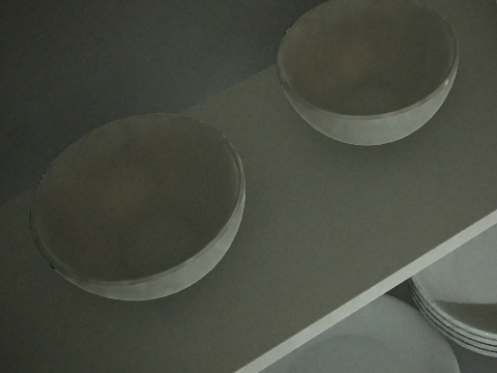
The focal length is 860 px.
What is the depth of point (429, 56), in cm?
62.7
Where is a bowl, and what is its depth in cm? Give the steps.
Pixel: (93, 211)
Edges: (30, 206), (244, 206)
Span in pixels = 244 − 30 = 214 px
True span ≈ 13.6 cm
Distance = focal length × true span ÷ span in pixels = 860 × 13.6 ÷ 214 = 54.7 cm
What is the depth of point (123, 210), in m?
0.589
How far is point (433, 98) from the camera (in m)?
0.560
